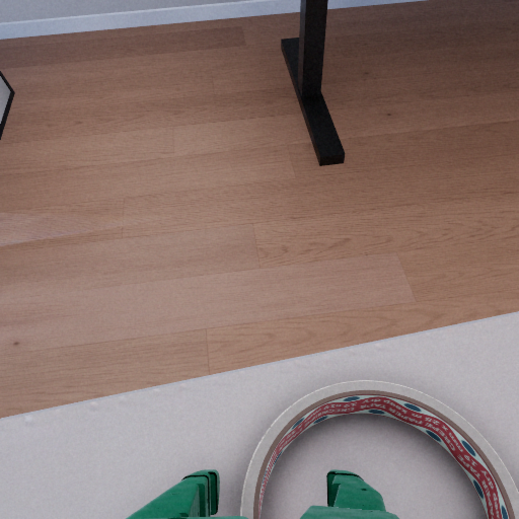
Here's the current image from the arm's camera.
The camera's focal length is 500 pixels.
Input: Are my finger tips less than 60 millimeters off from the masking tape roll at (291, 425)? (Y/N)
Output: Y.
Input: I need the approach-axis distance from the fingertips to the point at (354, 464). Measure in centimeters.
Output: 3.0 centimeters.
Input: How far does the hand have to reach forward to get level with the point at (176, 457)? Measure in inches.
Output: 1.3 inches.
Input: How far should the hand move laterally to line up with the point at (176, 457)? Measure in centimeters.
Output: 3.2 centimeters left.
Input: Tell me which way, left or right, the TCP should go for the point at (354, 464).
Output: Right.
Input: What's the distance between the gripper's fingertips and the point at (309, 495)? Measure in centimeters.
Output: 3.4 centimeters.
